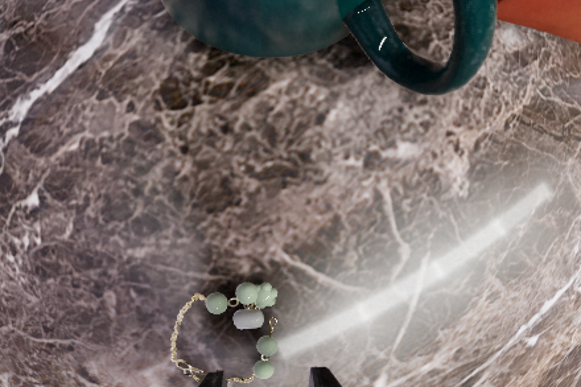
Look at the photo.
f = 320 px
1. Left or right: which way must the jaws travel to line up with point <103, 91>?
left
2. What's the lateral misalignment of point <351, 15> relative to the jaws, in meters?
right by 0.024 meters
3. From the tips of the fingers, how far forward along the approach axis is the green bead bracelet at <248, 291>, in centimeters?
2.6 centimeters
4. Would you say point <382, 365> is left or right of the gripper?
right
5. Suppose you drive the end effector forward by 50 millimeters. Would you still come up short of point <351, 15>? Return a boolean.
false
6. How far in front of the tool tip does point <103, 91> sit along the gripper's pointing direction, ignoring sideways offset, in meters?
0.056 meters
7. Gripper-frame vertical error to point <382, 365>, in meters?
down by 0.022 meters
